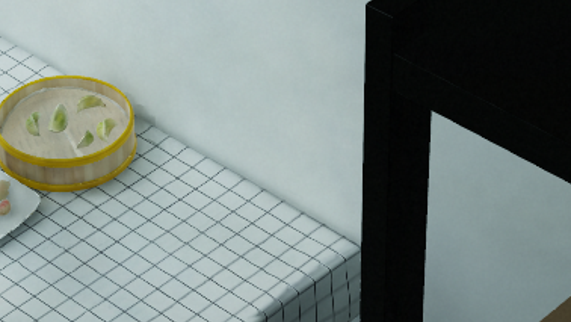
From the look of it, pixel (x=496, y=86) is 2.58 meters from the camera.
The round steamer basket located at (x=18, y=164) lies at roughly 4.32 meters from the camera.
distance from pixel (x=58, y=257) to the round steamer basket located at (x=18, y=164) is roughly 0.23 meters
In the real scene, pixel (x=188, y=171) and pixel (x=296, y=256) are separated by 0.31 meters, point to point.
From where the picture was taken, pixel (x=191, y=248) is about 4.20 meters away.
Pixel (x=212, y=226) is at a depth of 4.25 meters.
When pixel (x=296, y=256) and pixel (x=479, y=111) are compared by distance to the camera, the closer is pixel (x=479, y=111).
From the viewpoint of this photo, pixel (x=58, y=257) is 4.19 meters away.
